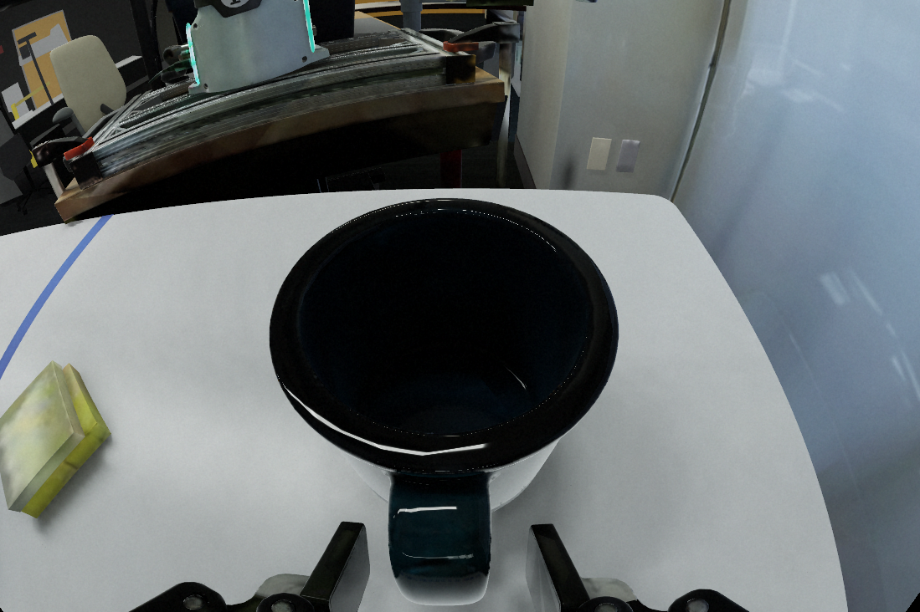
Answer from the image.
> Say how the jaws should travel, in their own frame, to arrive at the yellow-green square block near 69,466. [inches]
left by 8.8 inches, down by 1.0 inches, forward by 1.2 inches
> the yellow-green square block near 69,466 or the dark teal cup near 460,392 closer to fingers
the dark teal cup
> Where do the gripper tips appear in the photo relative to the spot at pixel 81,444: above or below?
below
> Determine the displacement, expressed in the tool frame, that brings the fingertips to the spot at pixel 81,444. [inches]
left by 8.4 inches, down by 0.5 inches, forward by 1.5 inches
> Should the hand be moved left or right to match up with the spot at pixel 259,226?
left
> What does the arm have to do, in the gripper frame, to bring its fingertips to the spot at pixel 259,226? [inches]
left by 6.3 inches, up by 5.4 inches, forward by 7.3 inches
